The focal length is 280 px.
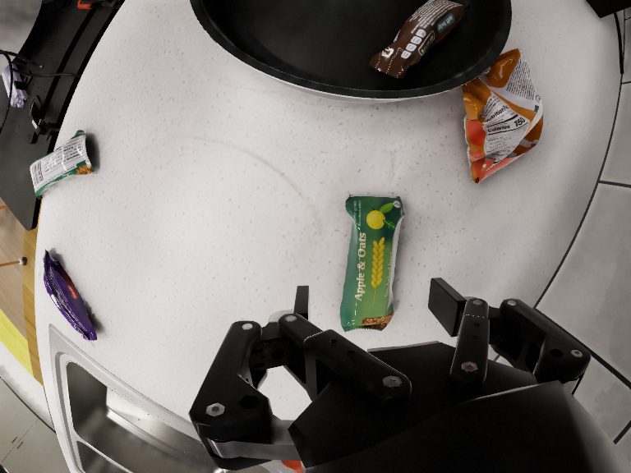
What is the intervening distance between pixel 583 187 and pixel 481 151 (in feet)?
0.689

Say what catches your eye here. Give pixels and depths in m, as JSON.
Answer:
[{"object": "purple wrapped snack bar", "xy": [75, 319], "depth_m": 0.245}, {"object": "green snack bar", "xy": [375, 240], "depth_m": 0.222}, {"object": "chip bag", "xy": [504, 135], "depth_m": 0.175}, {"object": "dark brown wrapped snack bar", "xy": [430, 30], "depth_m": 0.170}]

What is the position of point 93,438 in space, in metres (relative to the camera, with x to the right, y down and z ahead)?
(-0.558, 0.509, 0.393)

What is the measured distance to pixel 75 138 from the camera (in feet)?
0.666

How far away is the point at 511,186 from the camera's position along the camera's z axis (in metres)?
0.235

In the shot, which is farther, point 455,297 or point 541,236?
point 541,236

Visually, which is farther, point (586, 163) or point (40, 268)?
point (40, 268)

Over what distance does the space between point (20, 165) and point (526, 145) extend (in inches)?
28.83

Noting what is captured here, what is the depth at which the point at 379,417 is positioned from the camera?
0.061 metres

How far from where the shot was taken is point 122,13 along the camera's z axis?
0.185 m

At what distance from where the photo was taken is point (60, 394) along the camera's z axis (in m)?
0.320

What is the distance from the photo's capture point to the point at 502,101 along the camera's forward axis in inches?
6.69

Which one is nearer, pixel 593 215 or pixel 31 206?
pixel 593 215

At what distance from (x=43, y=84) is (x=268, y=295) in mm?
483

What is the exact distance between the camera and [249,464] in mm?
64

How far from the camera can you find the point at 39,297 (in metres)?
0.269

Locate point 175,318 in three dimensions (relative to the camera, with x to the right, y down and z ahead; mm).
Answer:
(-155, 90, 268)

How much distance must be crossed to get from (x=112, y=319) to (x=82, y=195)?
15.7 cm
